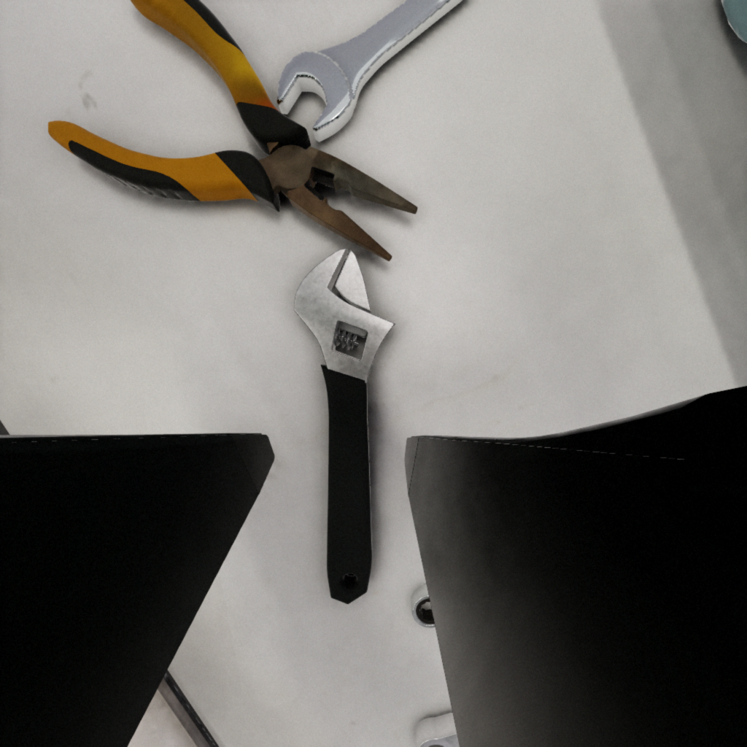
In the photo, the yellow long nose pliers seen at [203, 31] is found to the left of the gripper.
To land the fingertips on the silver open end wrench seen at [352, 65], translate the gripper zero centimetres right, thirteen centimetres up and ten centimetres forward.
The approach-axis offset between the TCP and the yellow long nose pliers seen at [203, 31] is ten centimetres.
Seen from the camera, the adjustable wrench seen at [351, 382] lies at a depth of twelve centimetres.
